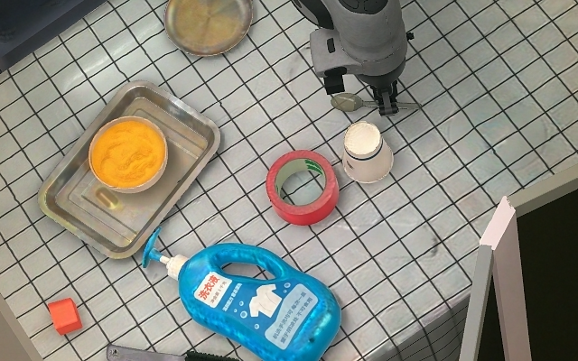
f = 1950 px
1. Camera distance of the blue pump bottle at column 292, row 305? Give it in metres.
2.66
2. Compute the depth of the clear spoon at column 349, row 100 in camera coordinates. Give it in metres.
2.83
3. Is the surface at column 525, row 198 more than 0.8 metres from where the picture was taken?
Yes.
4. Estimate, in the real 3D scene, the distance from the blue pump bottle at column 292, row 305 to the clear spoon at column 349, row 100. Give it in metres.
0.35
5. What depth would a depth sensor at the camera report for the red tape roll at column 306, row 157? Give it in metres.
2.76
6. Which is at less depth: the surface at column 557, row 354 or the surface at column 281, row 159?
surface at column 557, row 354
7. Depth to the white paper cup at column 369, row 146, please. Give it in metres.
2.71
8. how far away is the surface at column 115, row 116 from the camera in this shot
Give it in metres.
2.87
